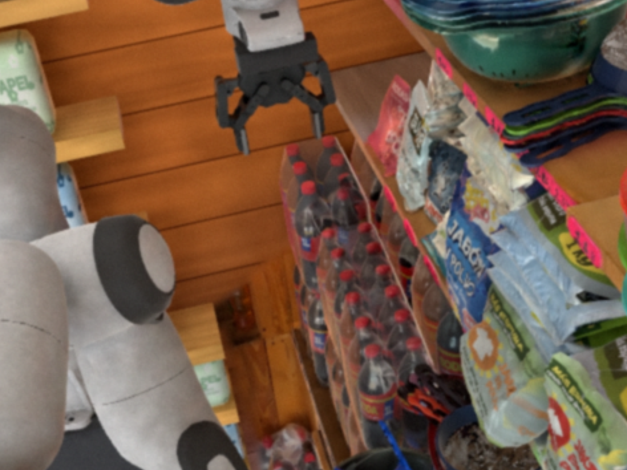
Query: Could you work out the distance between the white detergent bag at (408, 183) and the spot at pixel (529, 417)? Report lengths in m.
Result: 0.607
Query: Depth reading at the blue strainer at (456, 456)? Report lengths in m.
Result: 1.355
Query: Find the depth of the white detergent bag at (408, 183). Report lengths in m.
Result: 1.655
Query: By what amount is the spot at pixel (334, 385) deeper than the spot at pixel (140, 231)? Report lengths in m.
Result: 1.176
